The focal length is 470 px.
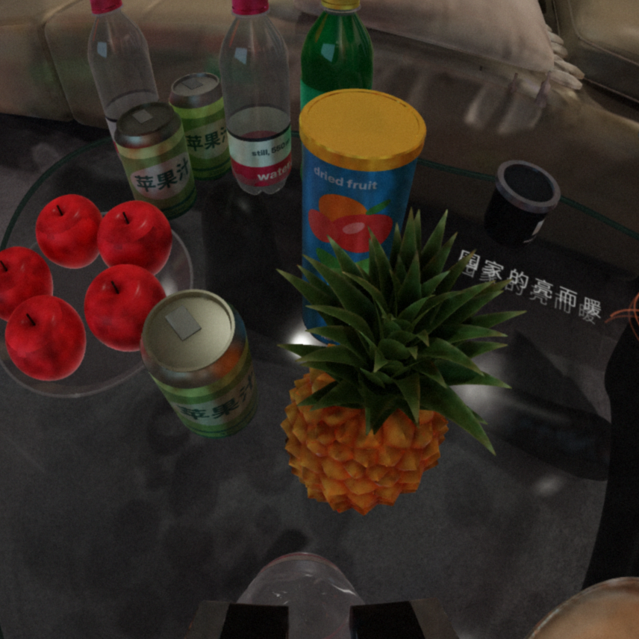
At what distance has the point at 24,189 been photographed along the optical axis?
40.65 inches

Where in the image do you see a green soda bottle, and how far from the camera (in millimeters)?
(333,69), 336 millimeters

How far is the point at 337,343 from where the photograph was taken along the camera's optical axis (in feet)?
1.267

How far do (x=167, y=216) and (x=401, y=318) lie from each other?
13.96 inches

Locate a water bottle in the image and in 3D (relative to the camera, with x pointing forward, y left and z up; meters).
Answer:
(133, 81), at (0.401, 0.187, 0.239)

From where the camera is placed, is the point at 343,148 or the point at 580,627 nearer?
the point at 343,148

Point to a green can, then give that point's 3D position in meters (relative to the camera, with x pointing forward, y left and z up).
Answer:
(171,177), at (0.414, 0.141, 0.135)

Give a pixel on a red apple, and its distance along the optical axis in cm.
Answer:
[51,348], 31.1 cm

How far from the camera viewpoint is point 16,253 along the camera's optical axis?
34.8 centimetres

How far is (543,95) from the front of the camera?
559 mm

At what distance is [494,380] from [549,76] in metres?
0.569

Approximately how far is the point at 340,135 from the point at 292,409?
15.3 centimetres

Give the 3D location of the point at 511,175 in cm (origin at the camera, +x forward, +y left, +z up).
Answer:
(42.4, -19.3, 14.3)

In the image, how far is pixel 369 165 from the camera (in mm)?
225

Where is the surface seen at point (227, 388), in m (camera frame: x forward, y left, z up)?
(0.276, 0.056, -0.042)

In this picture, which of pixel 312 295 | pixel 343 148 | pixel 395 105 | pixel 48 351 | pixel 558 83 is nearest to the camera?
pixel 312 295

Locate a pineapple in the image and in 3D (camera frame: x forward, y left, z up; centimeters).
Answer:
[392, 385], at (20.1, -3.2, -2.9)

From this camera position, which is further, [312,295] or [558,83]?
[558,83]

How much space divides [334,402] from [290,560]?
10.9 cm

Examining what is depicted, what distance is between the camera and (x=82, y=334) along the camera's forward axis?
34.2 centimetres

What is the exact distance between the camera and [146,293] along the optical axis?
1.097 ft

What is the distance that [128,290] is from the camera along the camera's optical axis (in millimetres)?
332
